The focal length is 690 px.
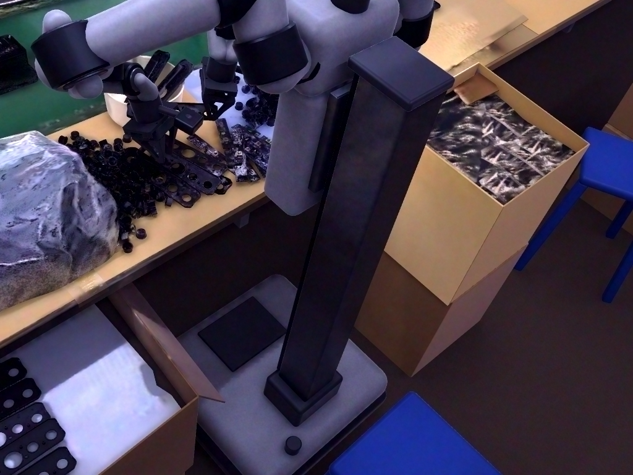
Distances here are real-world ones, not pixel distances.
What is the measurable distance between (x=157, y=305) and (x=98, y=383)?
2.647 feet

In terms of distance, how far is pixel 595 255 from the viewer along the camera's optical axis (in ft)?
8.511

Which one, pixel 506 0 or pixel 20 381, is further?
pixel 506 0

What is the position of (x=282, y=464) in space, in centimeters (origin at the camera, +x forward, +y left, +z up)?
(168.1, 8.2, -55.0)

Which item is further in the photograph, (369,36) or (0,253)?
(0,253)

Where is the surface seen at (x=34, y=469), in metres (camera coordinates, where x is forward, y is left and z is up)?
(1.213, 0.493, -0.405)

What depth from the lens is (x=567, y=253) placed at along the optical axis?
8.449ft

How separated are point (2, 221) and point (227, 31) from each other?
54.1 centimetres

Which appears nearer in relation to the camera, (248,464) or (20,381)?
(20,381)

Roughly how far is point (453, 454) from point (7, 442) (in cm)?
88.9

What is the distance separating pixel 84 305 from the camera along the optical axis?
1267 millimetres

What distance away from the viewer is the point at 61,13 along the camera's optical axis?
885 mm

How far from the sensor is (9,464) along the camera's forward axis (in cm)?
121.3

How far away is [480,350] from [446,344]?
0.136m

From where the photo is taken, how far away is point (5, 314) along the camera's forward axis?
1.209 meters

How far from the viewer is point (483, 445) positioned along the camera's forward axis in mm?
2022

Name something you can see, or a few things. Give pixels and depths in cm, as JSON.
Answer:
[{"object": "long dark circuit board", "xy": [230, 159], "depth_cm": 152.5}, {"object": "black plate", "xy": [186, 190], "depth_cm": 145.1}]

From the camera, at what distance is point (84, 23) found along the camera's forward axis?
0.875m
